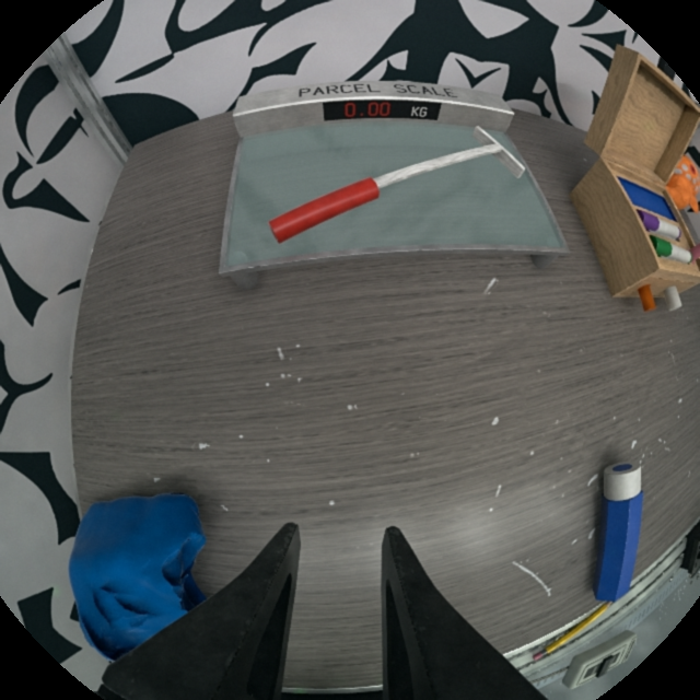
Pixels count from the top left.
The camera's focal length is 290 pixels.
- How much distance separates the camera from the green marker near (667, 249)? No need to be exact. Say it as you would aloud.
- six inches
- So how far away from us is the blue hexagonal prism near (619, 515) in this picture? No need to be exact. Say it as you would aloud.
- six inches
- Estimate depth: the spot at (442, 515). No need to be exact. Say it as you would aloud.
- eight inches
- Could you check if the blue white cylinder near (626, 479) is closer to the camera than 3 inches?
- nope
- Depth reading at the spot at (381, 49)? No need to be exact. Say it as you would aloud.
- ten inches
- Of the spot at (129, 210) and the spot at (572, 483), which sits deeper in the scene?
- the spot at (129, 210)
- What's the straight distance from the purple-capped marker near (650, 219) over to the blue hexagonal prism near (619, 515)? No need to be exact. Say it as you would aloud.
- twelve inches
- please estimate depth for the spot at (304, 406)
No need to be exact. Say it as you would aloud.
- eight inches
